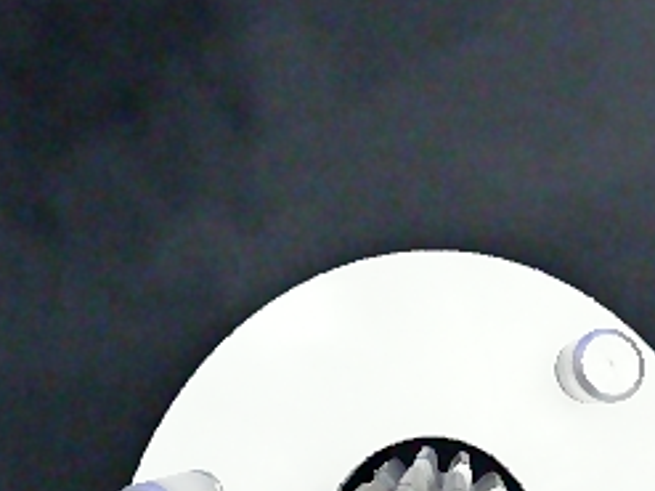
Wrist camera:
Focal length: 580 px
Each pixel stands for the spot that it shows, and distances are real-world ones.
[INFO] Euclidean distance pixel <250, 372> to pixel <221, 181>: 55 millimetres
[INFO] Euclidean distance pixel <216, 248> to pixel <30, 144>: 66 millimetres
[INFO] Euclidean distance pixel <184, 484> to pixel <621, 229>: 117 millimetres
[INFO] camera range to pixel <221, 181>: 173 millimetres
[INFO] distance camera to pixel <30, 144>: 189 millimetres
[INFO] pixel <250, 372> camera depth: 149 millimetres
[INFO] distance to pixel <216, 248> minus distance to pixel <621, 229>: 24 millimetres
